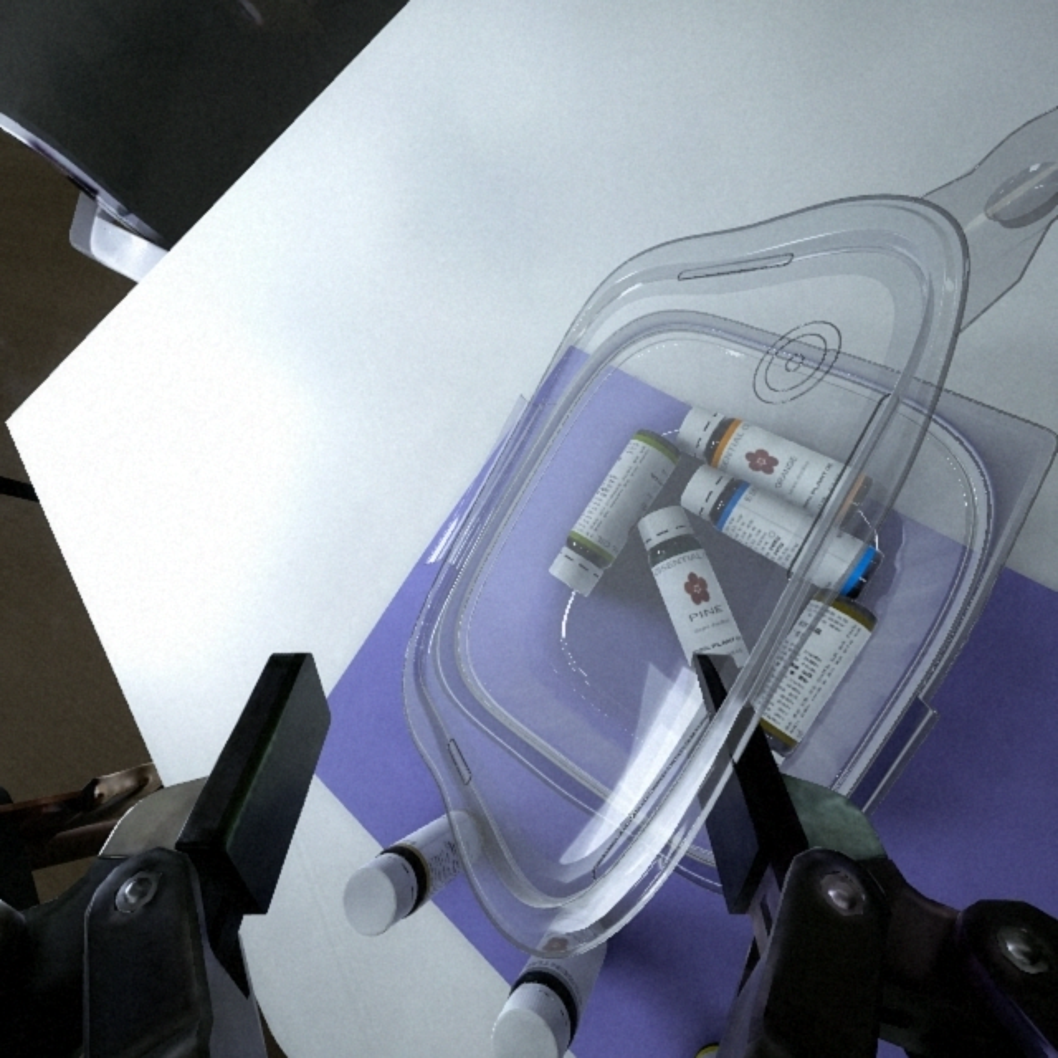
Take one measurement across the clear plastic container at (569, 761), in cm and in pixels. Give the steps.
Actual size ≈ 16.5 cm
Opposite edges: (510, 943), (938, 187)
Size in pixels = √((938 − 510)² + (943 − 187)²) = 869 px
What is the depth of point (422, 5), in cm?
40.1
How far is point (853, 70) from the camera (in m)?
0.291
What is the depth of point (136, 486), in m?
0.381
